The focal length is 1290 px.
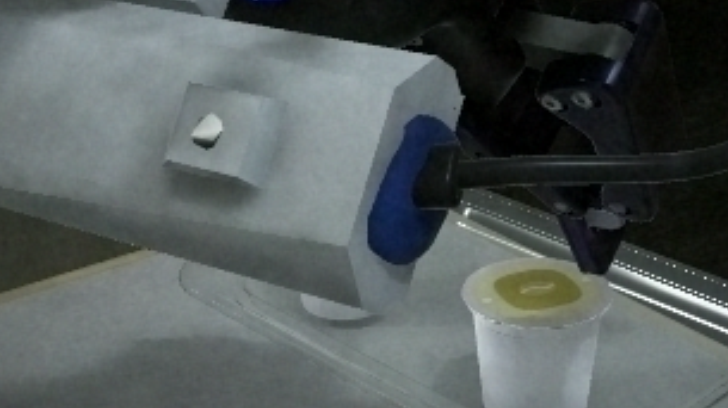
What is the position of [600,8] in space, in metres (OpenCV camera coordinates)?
(0.055, -0.045, 0.295)

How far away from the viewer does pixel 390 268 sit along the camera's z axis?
0.21 metres

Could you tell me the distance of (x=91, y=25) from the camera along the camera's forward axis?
9.28 inches

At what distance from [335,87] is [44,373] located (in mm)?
315

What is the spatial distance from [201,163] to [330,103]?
2.3 centimetres

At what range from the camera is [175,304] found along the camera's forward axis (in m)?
0.53

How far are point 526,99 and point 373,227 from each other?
140mm

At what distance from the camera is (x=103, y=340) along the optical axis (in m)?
0.51

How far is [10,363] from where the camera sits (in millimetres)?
494

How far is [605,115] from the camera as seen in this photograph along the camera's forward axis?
0.949 feet

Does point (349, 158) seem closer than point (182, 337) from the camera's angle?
Yes

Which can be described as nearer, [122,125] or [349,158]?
[349,158]

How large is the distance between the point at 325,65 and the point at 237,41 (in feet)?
0.07

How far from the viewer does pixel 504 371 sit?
1.382 feet

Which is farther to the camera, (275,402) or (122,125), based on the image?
(275,402)

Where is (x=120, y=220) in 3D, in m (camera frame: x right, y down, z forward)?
(-0.042, 0.003, 0.226)

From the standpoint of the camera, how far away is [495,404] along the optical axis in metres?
0.43
